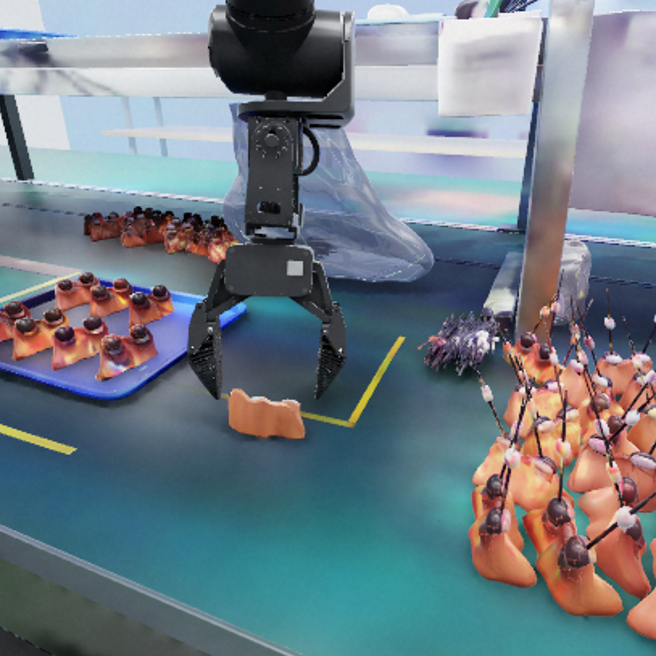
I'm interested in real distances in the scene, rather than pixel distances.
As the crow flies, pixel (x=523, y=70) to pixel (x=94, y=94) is 679 millimetres.
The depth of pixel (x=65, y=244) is 1089 millimetres.
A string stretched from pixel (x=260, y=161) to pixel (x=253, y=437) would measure 262 millimetres.
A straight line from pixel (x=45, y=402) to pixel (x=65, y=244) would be 647 millimetres long.
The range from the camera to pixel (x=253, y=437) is 488 millimetres.
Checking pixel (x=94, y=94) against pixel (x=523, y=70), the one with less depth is pixel (x=523, y=70).
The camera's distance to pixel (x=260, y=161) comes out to 406 millimetres.
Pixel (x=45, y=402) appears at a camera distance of 562 millimetres.
